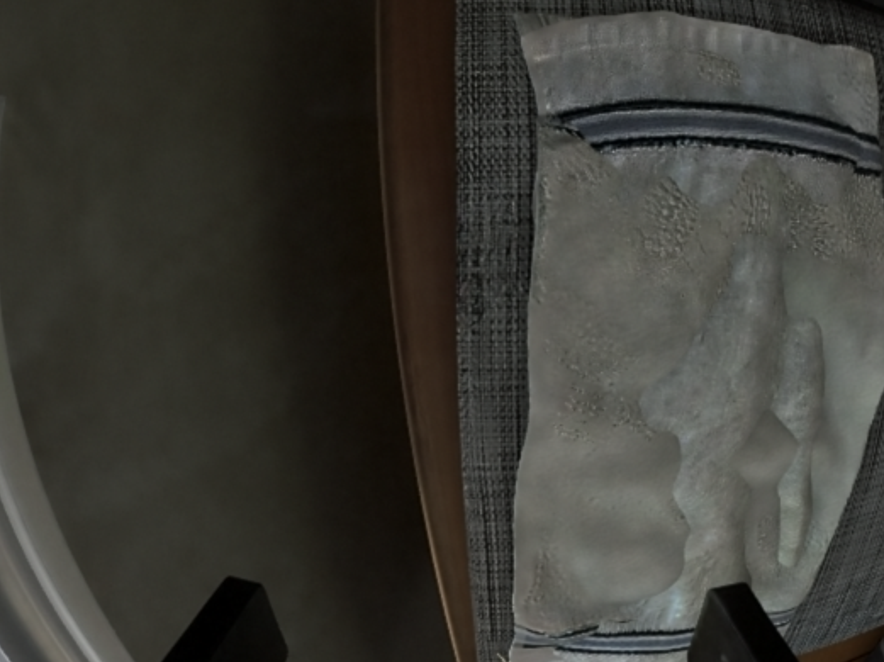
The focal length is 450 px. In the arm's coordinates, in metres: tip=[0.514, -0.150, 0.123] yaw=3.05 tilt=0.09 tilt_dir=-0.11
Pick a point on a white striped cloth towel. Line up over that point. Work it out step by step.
White striped cloth towel: pixel (764, 243)
Spot straight below the gripper: (515, 423)
Gap right in the picture: about 0.090 m
Gap up in the picture: about 0.069 m
Picture right, in the arm's axes = (cos(yaw), sin(yaw)) = (cos(3.05), sin(3.05)) = (-0.996, 0.091)
Picture up, in the arm's axes = (-sin(yaw), cos(yaw)) = (-0.091, -0.996)
Move = gap right * picture right + gap up * picture up = 0.090 * (-0.996, 0.091) + 0.069 * (-0.091, -0.996) = (-0.096, -0.061) m
Target = tip + move = (0.514, -0.150) + (-0.096, -0.061) = (0.418, -0.211) m
Length of the move = sqrt((-0.096)^2 + (-0.061)^2) = 0.114 m
Lined up before moving (within 0.02 m)? 0.114 >= 0.02, so no
